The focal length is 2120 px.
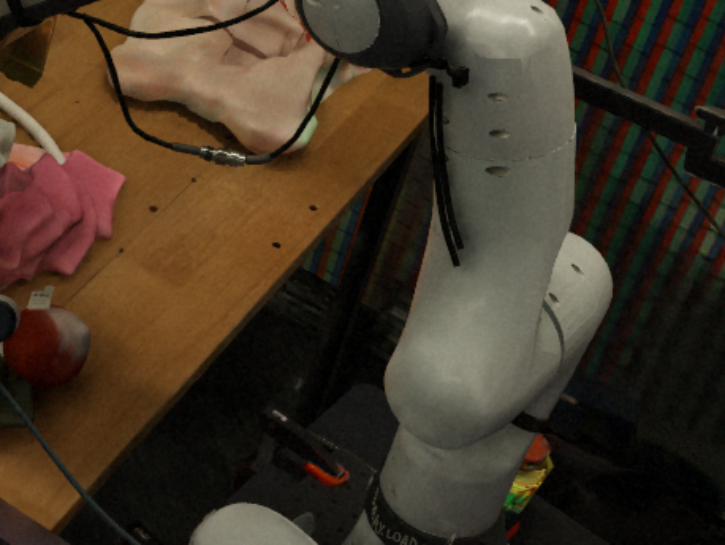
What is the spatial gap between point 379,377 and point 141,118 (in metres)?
1.18

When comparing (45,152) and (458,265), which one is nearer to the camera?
(458,265)

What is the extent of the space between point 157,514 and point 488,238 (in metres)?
1.50

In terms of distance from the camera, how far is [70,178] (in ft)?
6.90

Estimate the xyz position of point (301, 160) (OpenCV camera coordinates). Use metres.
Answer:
(-0.066, -0.120, 2.277)

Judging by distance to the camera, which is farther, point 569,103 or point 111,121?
point 111,121

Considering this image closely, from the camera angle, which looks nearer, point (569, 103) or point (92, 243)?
point (569, 103)

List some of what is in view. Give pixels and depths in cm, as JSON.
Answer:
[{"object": "pink cloth", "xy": [76, 211], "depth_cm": 205.2}]

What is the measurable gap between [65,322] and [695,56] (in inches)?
49.01

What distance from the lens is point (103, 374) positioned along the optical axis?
6.449 ft

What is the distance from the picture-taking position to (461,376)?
1642 mm

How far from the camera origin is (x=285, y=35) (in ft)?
7.48

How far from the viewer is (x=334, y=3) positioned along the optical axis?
154.3 centimetres

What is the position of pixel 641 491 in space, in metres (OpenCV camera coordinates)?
(0.424, 0.333, 3.228)

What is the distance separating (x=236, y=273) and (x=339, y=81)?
365 millimetres

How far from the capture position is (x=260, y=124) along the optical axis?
222.9 centimetres

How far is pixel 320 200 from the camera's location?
7.332 feet

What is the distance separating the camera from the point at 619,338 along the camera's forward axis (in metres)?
3.14
